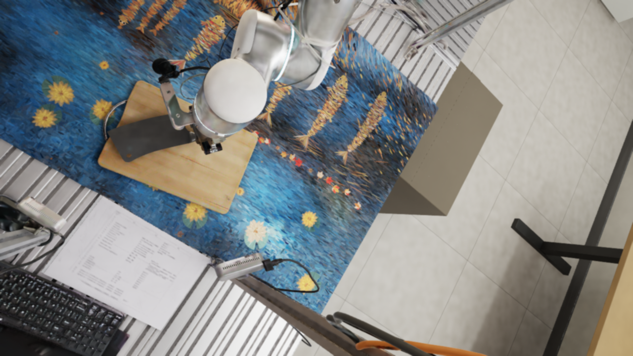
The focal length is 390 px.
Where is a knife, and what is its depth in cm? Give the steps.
Location: (140, 145)
Edge pixels: (146, 118), (156, 150)
Size in pixels = sqrt((156 - 146)^2 + (150 - 118)^2) = 34 px
Actual size ≈ 8.1 cm
Distance from the camera = focal length * actual size / size in pixels = 390 * 8.1 / 34 = 92.9 cm
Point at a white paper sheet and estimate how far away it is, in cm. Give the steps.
Location: (126, 256)
Edge pixels: (70, 232), (182, 298)
Size in pixels = sqrt((182 - 70)^2 + (298 - 232)^2) = 130 px
Actual size ≈ 30.7 cm
Distance from the camera = focal length * actual size / size in pixels = 390 * 30.7 / 130 = 92.1 cm
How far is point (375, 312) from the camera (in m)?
2.086
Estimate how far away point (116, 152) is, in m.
0.945
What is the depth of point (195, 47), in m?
1.051
